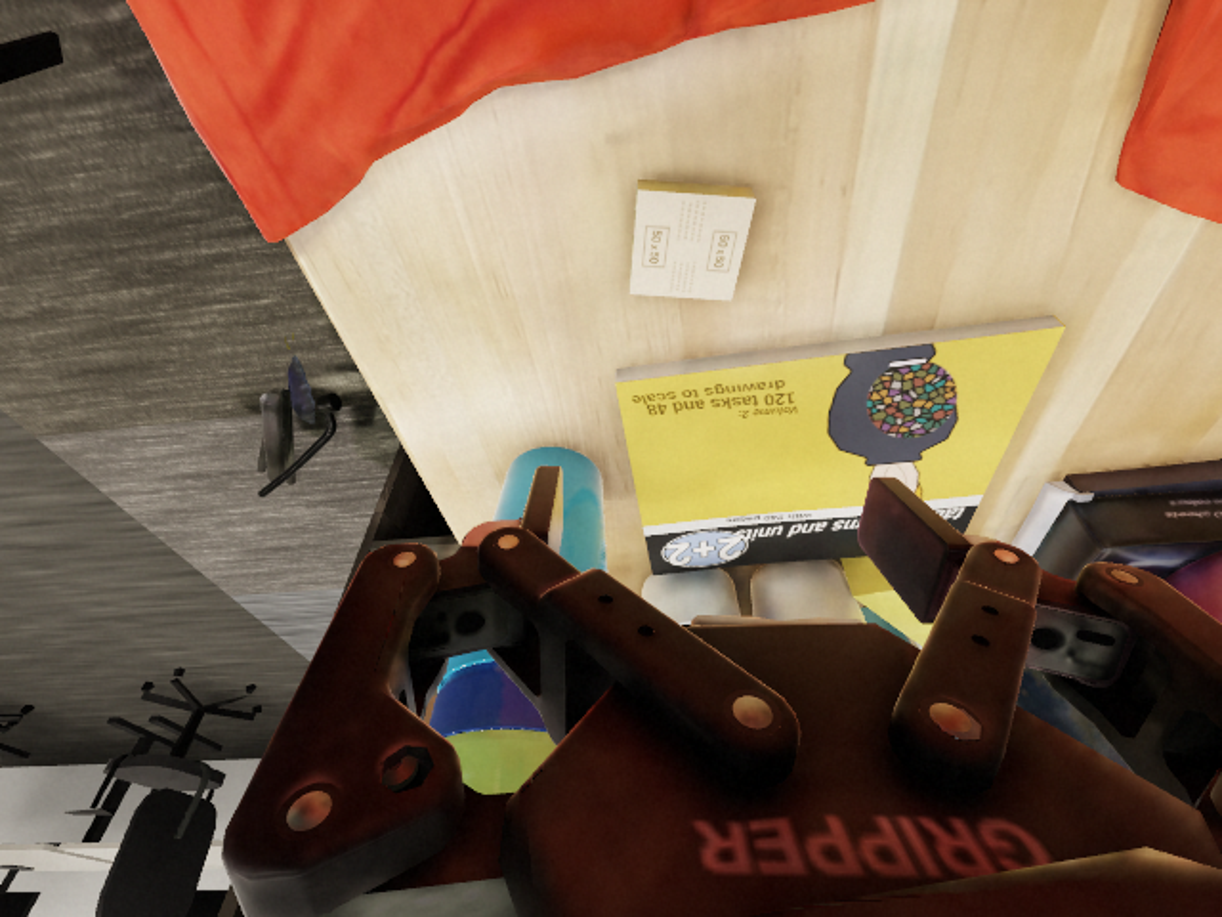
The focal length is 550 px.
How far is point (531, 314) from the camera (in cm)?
28.6
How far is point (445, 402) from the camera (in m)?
0.329
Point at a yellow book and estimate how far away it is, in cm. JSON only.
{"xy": [758, 480], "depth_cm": 35.7}
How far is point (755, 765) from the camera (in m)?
0.062
